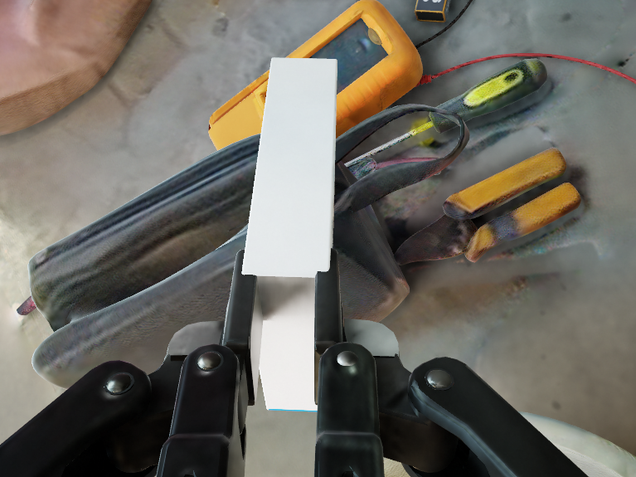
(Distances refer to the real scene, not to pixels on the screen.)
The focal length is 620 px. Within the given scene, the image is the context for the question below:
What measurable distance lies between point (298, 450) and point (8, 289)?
0.336 m

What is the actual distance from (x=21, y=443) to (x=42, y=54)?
0.522 metres

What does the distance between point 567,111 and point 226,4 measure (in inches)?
13.27

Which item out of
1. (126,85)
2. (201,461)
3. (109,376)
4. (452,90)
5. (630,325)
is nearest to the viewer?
(201,461)

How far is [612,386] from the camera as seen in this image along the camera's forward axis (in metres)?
0.434

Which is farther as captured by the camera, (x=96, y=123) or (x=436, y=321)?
(x=96, y=123)

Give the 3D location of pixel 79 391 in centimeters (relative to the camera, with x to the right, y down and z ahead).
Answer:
(-4.7, 3.0, 12.3)

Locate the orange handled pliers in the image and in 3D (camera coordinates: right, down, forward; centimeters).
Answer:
(458, 206), at (10.5, -2.4, 46.5)

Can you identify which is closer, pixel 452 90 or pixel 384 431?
pixel 384 431

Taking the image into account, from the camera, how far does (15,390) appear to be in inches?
23.03

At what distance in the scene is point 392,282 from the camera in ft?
1.416

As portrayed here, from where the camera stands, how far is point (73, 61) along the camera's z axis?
1.935 feet

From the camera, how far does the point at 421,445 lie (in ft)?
0.417

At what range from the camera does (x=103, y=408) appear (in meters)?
0.120

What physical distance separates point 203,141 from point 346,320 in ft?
1.523

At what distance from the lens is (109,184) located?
605 millimetres

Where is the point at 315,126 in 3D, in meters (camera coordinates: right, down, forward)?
(-0.001, -0.034, 0.188)

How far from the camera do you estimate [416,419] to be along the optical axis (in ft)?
0.406
